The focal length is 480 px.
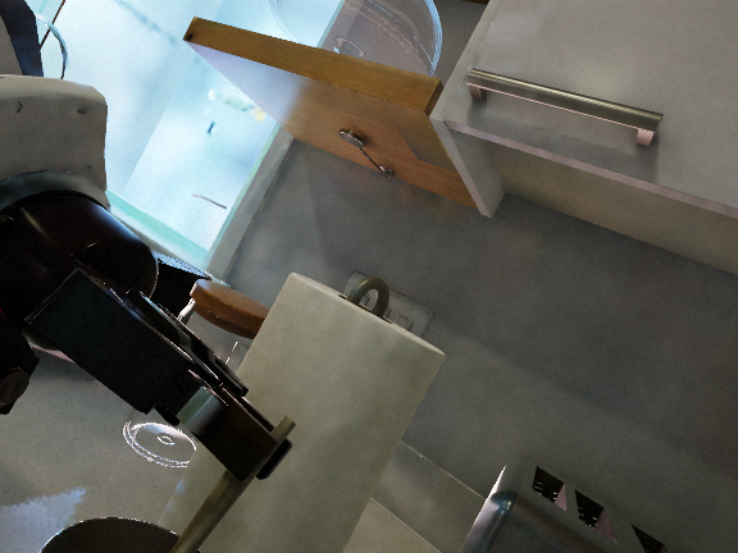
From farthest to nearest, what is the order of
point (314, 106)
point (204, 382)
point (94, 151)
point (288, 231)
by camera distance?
1. point (288, 231)
2. point (314, 106)
3. point (94, 151)
4. point (204, 382)

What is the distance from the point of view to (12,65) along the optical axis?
253mm

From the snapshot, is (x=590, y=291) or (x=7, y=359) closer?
(x=7, y=359)

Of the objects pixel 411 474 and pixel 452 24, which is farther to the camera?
pixel 452 24

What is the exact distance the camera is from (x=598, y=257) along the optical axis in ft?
2.355

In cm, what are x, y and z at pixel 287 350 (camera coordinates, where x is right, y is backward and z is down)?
(-4.8, -27.8, 4.3)

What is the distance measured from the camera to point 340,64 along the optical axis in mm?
563

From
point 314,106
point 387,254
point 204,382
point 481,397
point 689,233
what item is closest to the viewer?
point 204,382

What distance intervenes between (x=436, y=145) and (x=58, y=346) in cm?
49.7

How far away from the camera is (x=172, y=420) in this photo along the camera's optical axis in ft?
0.661

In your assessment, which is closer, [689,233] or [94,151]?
[94,151]

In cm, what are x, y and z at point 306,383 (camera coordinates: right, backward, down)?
(-3.6, -27.0, 6.1)

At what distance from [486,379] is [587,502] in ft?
0.701

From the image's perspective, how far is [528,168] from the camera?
648mm

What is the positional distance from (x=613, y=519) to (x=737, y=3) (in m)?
0.516

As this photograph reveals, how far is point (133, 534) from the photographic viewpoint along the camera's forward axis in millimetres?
216

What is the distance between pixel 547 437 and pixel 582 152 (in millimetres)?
432

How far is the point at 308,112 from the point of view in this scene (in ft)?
2.393

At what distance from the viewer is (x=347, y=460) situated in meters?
0.279

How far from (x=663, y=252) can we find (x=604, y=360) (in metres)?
0.173

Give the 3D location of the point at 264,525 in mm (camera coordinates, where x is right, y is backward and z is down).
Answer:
(-60, -269, 142)

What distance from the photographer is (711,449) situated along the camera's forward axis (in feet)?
2.034
